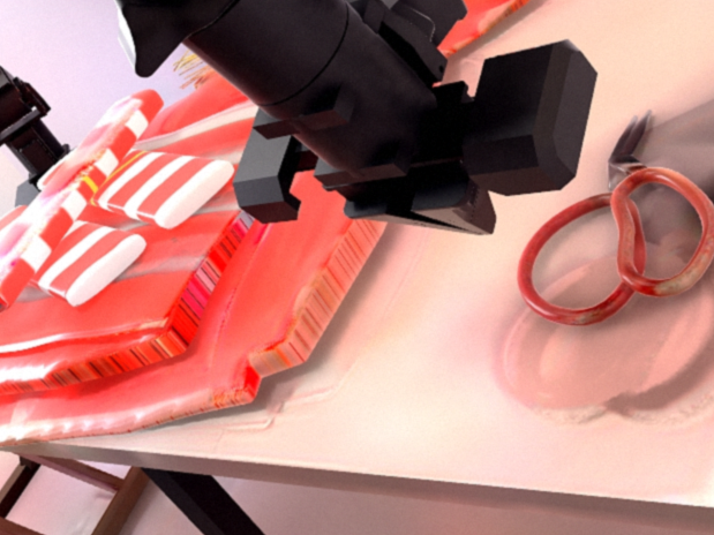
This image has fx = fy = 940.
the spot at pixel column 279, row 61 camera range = 0.362 m
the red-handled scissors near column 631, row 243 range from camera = 0.497 m
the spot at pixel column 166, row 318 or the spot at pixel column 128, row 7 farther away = The spot at pixel column 166, row 318
